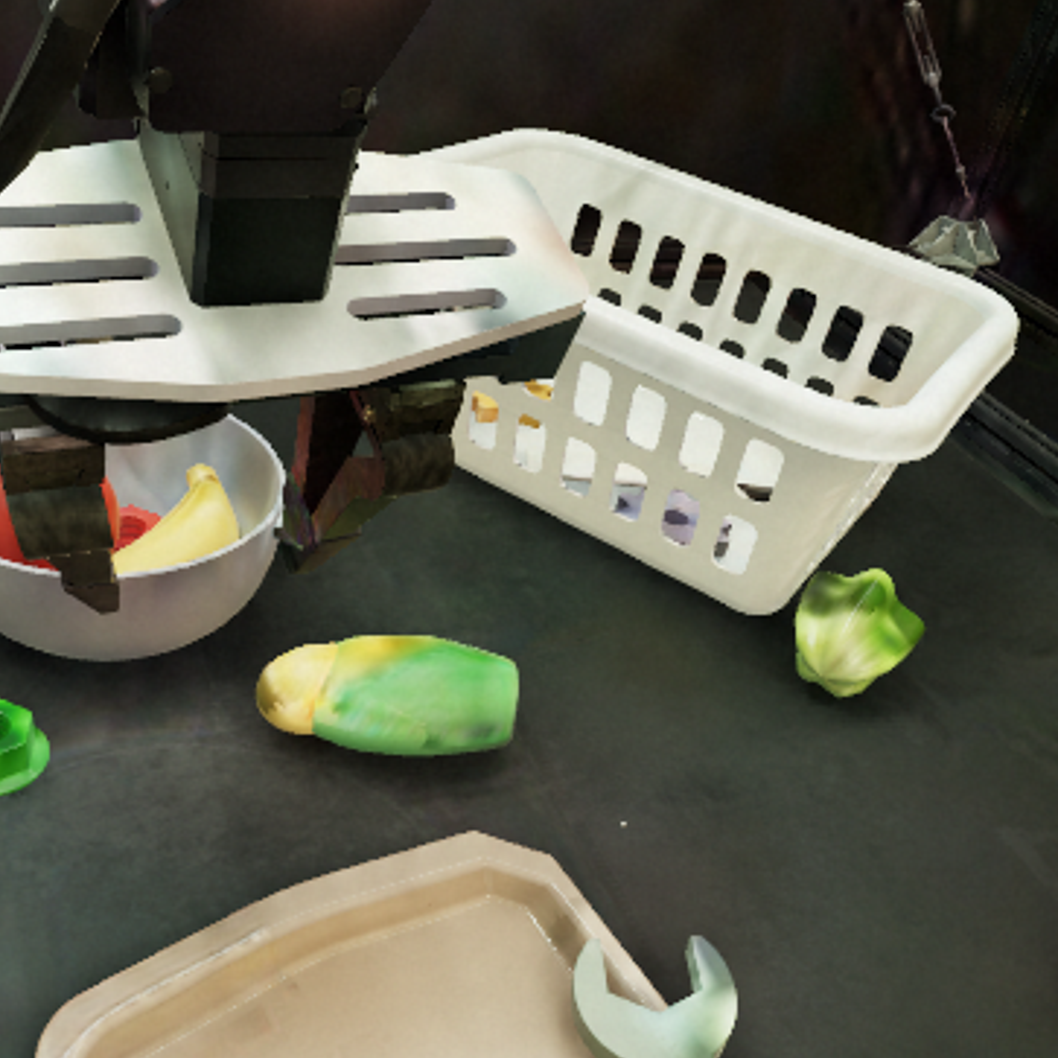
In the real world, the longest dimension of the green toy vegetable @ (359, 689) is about 0.08m.
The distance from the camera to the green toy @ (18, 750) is 0.33m.
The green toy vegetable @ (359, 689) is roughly 0.04m across.
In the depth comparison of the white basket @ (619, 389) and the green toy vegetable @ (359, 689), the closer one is the green toy vegetable.
